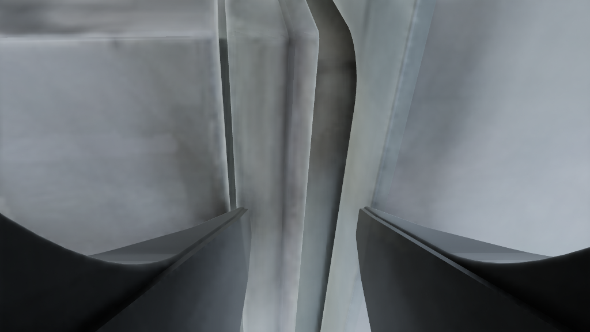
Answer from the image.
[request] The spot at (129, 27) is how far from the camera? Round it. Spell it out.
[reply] Nine centimetres
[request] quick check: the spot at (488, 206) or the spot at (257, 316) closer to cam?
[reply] The spot at (488, 206)
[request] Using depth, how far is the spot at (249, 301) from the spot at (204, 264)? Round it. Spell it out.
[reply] Ten centimetres
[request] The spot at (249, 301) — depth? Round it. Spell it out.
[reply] Sixteen centimetres
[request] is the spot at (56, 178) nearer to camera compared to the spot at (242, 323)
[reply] Yes
